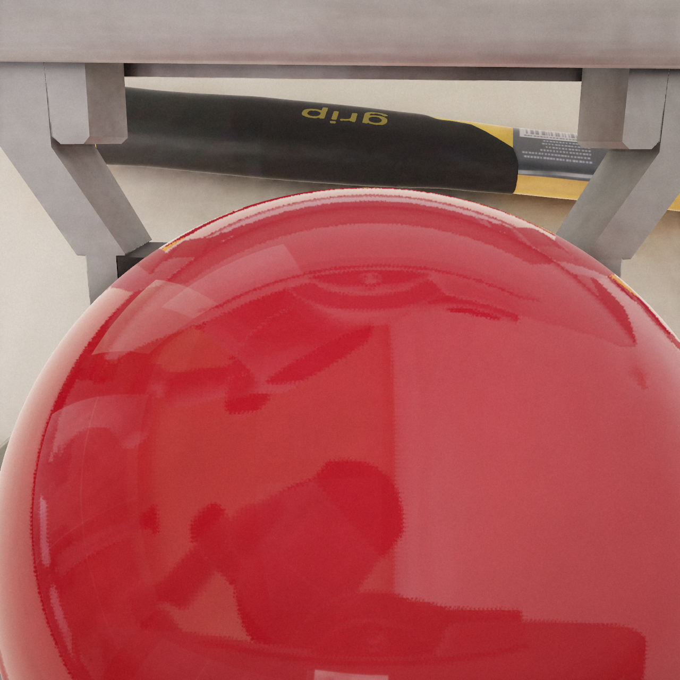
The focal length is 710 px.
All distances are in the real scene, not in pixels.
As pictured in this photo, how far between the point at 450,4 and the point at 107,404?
0.069 metres

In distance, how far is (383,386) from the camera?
0.059m

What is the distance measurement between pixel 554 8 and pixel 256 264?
5.8 centimetres

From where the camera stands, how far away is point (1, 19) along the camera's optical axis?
0.314ft

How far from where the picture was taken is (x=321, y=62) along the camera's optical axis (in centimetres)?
10.1

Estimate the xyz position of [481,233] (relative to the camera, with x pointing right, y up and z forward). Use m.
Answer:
(0.015, 0.011, 0.076)

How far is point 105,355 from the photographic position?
7.0 centimetres

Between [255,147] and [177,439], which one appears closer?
[177,439]

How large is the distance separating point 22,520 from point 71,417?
10 millimetres

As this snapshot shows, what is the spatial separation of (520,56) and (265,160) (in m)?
0.146

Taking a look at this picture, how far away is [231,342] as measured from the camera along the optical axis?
6.4 centimetres

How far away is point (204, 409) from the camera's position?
0.199 ft

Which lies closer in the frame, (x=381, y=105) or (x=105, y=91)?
(x=105, y=91)

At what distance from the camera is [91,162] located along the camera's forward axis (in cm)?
12.0

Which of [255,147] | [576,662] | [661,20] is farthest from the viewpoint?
[255,147]

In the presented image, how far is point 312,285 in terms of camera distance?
0.067m

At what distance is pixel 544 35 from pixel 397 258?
4.9cm

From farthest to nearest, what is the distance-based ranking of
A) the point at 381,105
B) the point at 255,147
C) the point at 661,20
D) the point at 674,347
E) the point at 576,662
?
the point at 381,105 → the point at 255,147 → the point at 661,20 → the point at 674,347 → the point at 576,662

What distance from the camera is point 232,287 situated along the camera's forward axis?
0.227 ft

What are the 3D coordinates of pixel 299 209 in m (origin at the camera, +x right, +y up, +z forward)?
(-0.005, 0.015, 0.080)

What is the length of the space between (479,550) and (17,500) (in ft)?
0.145

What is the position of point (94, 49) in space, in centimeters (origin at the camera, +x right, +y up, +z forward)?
(-3.4, 4.0, 9.8)

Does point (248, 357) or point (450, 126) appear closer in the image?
point (248, 357)
